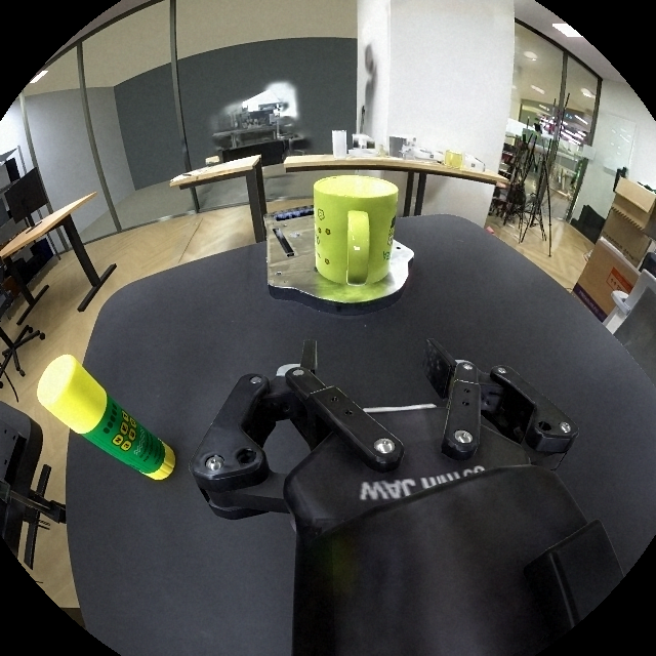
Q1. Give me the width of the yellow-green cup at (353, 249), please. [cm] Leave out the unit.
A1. 8.0

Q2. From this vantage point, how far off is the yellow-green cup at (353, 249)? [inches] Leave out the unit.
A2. 8.2

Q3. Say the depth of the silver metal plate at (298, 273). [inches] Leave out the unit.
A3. 11.5

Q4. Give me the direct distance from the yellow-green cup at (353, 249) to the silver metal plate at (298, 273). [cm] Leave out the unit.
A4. 10.0

